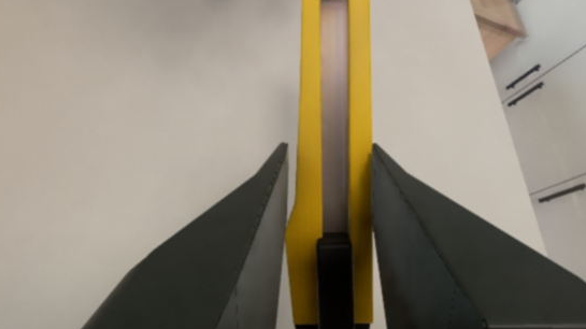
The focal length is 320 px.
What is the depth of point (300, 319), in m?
0.12
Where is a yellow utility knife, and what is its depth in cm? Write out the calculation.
Pixel: (339, 88)
Edges: (298, 137), (371, 137)
Size in pixels = 371 - 298 = 73 px
True size ≈ 2.6 cm
Depth = focal length · true size / size in pixels = 320 · 2.6 / 73 = 11.4 cm
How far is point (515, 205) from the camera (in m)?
0.30
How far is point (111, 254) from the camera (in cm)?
17.3
